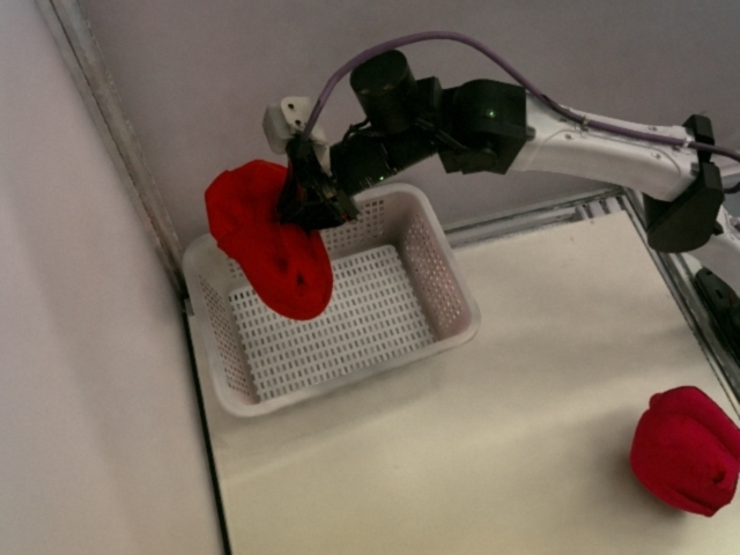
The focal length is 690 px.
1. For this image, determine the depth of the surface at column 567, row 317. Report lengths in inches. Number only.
40.2
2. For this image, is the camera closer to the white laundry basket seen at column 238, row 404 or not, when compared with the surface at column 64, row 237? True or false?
False.
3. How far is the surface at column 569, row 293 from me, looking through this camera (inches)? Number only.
41.0
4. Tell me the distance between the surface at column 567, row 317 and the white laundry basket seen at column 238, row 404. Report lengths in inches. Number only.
19.5
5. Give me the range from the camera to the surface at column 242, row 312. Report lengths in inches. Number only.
39.5
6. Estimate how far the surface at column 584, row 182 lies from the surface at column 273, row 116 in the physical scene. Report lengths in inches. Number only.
27.6
